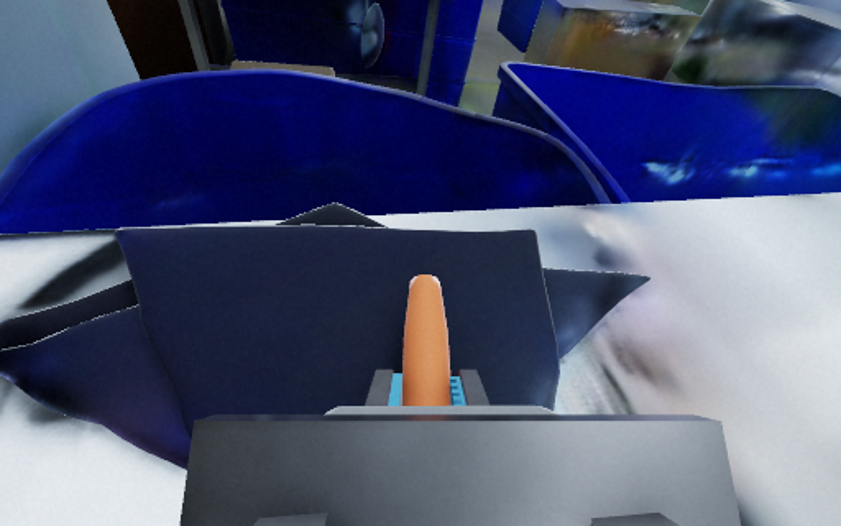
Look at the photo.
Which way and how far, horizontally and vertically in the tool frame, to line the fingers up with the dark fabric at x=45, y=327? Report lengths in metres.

0.155 m left, then 0.015 m up

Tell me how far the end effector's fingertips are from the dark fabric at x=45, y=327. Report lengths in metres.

0.158 m

